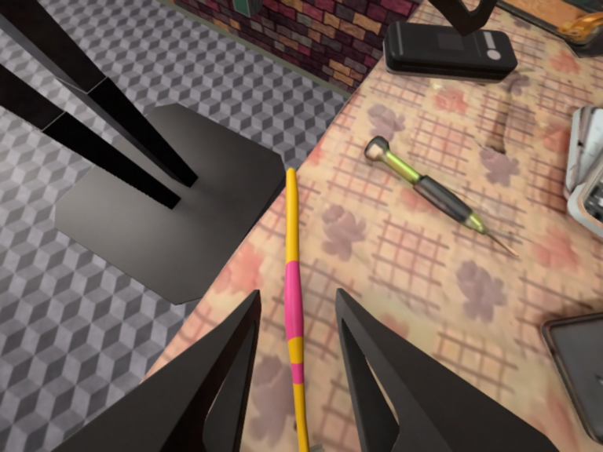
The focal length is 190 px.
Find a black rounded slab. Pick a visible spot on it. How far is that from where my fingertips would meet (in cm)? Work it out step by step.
Where the fingertips would meet: at (298, 298), depth: about 10.6 cm
Black rounded slab: at (482, 41), depth: about 18.3 cm
Forward = object depth - fingertip depth = 18.3 - 10.6 = 7.7 cm
Right of the fingertips: about 17.4 cm
Down from the fingertips: about -21.5 cm
Straight-line distance = sqrt(forward^2 + right^2 + down^2) = sqrt(7.7^2 + 17.4^2 + (-21.5)^2) = 28.7 cm
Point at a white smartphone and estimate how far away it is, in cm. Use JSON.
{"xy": [591, 129], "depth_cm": 16.9}
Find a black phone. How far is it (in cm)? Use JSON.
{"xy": [479, 76], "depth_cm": 18.5}
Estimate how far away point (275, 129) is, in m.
1.070
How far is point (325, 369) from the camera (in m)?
0.116
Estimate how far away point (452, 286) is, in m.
0.133
